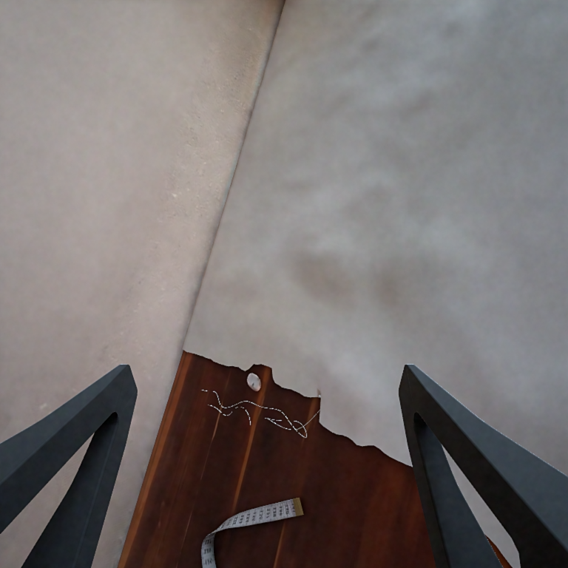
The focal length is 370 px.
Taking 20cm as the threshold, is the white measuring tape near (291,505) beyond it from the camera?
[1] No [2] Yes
[2]
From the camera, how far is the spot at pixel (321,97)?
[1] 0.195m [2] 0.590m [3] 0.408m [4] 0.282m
[2]
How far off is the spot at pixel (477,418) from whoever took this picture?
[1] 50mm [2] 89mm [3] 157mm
[2]
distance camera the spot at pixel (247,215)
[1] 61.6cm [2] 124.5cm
[1]
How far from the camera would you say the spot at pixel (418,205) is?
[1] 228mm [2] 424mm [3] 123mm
[2]
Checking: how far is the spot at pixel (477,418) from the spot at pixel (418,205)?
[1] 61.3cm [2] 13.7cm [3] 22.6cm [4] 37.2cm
[4]
